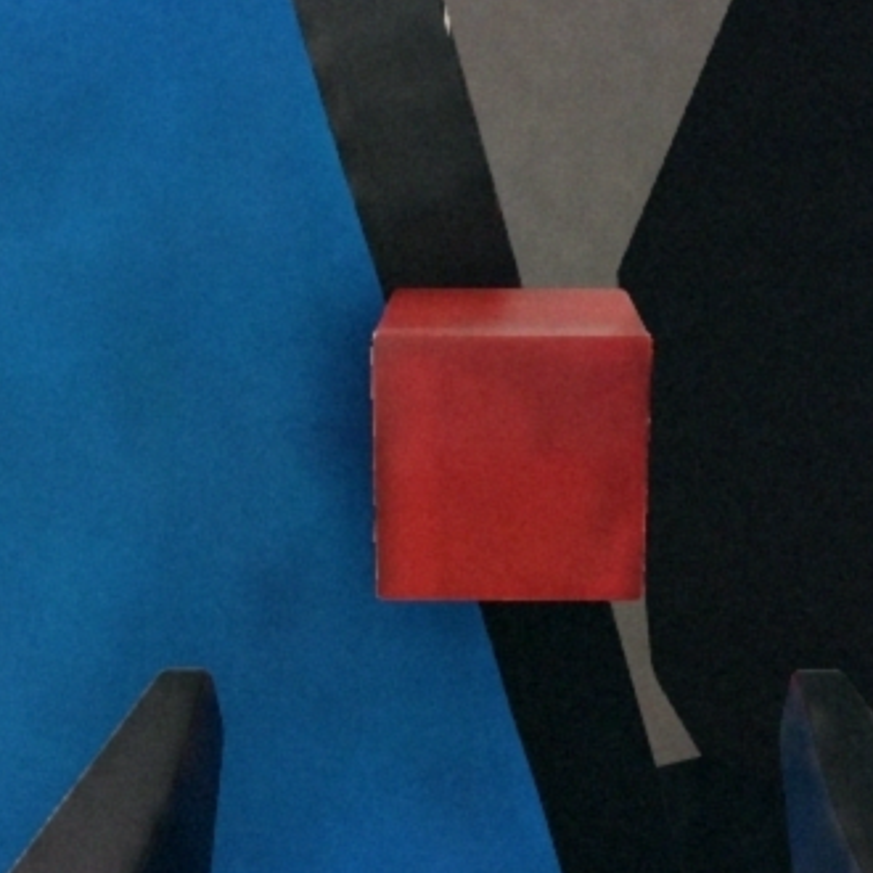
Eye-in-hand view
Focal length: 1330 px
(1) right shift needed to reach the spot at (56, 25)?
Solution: Nope.
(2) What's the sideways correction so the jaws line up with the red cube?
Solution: Right: 0.2 inches.
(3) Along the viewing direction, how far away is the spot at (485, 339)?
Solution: 5.4 inches.
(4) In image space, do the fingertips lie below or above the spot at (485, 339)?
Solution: Below.
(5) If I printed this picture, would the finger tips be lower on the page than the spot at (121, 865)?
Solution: Nope.
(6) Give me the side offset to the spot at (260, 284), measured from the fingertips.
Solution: Left: 1.2 inches.
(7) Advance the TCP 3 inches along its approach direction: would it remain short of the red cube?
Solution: Nope.
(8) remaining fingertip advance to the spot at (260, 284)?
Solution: 2.5 inches.
